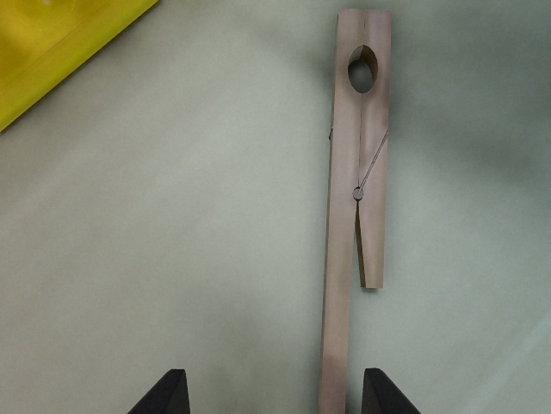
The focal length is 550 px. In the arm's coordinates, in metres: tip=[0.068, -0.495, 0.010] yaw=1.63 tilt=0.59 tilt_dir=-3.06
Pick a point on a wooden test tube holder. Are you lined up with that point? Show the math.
Wooden test tube holder: at (353, 141)
Going straight down, the gripper lands at: (281, 347)
Gap right in the image ~ 0.023 m
Gap up in the image ~ 0.066 m
Image right, in the arm's axes = (cos(yaw), sin(yaw)) = (cos(1.63), sin(1.63)) = (-0.059, 0.998)
Image up, in the arm's axes = (-sin(yaw), cos(yaw)) = (-0.998, -0.059)
Move = gap right * image right + gap up * image up = 0.023 * (-0.059, 0.998) + 0.066 * (-0.998, -0.059) = (-0.067, 0.019) m
New position = tip + move = (0.068, -0.495) + (-0.067, 0.019) = (0.001, -0.476) m
Distance to move = sqrt((-0.067)**2 + 0.019**2) = 0.070 m
Lined up (within 0.02 m)? 0.070 >= 0.02, so no
